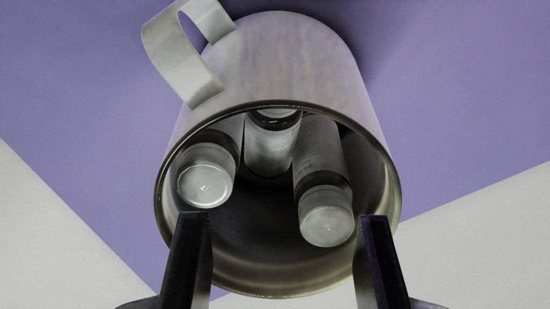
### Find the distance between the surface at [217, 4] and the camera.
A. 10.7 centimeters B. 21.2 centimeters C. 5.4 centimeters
B.

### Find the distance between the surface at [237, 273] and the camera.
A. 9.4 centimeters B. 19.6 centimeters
B.

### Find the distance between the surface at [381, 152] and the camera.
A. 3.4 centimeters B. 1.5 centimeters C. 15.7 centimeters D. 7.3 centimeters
C.

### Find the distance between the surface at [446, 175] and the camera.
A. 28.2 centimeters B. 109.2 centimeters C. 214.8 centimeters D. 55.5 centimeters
A.

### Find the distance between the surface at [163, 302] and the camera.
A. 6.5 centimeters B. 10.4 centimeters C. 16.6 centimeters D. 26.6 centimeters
B.

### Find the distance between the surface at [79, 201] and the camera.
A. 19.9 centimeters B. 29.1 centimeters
B.

